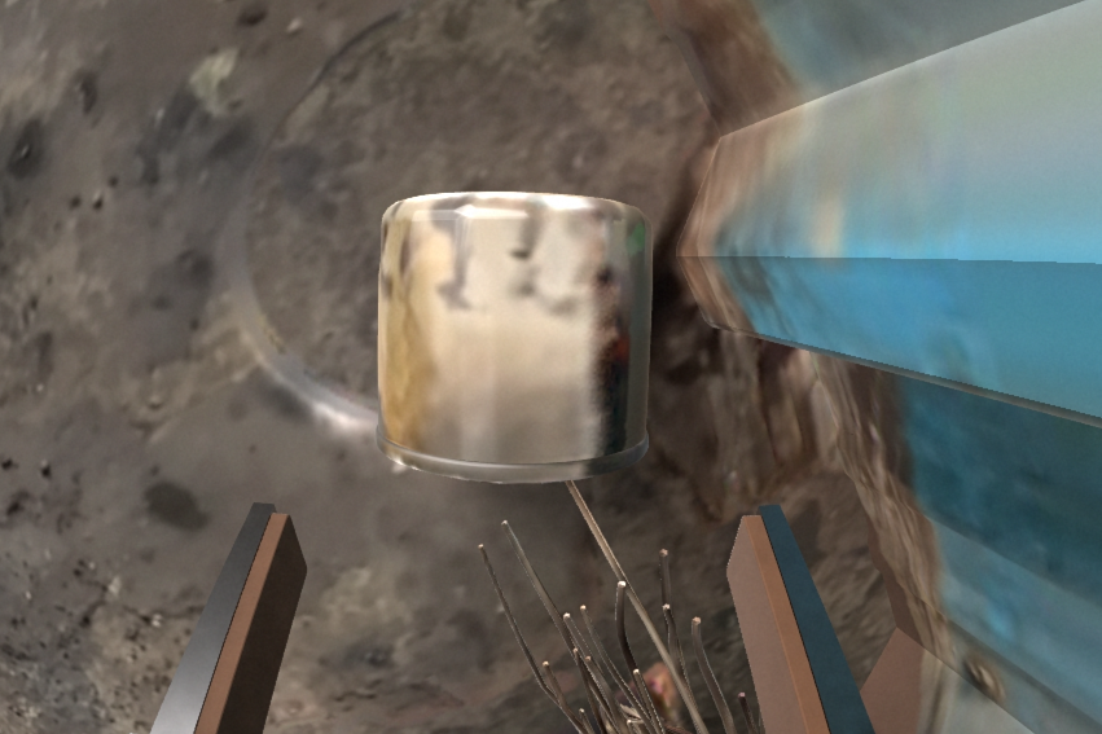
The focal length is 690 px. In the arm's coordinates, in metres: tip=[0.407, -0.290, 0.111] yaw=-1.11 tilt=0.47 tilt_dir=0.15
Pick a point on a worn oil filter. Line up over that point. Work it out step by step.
Worn oil filter: at (494, 306)
Spot straight below the gripper: (472, 423)
Gap right in the image ≈ 0.000 m
Gap up in the image ≈ 0.039 m
Image right, in the arm's axes = (cos(yaw), sin(yaw)) = (cos(-1.11), sin(-1.11)) = (0.445, -0.896)
Image up, in the arm's axes = (-sin(yaw), cos(yaw)) = (0.896, 0.445)
Move = gap right × image right + gap up × image up = 0.000 × (0.445, -0.896) + 0.039 × (0.896, 0.445) = (0.035, 0.017) m
New position = tip + move = (0.407, -0.290) + (0.035, 0.017) = (0.442, -0.273) m
Length of the move = √(0.035² + 0.017²) = 0.039 m
Lined up before moving (within 0.02 m)? 0.039 ≥ 0.02, so no
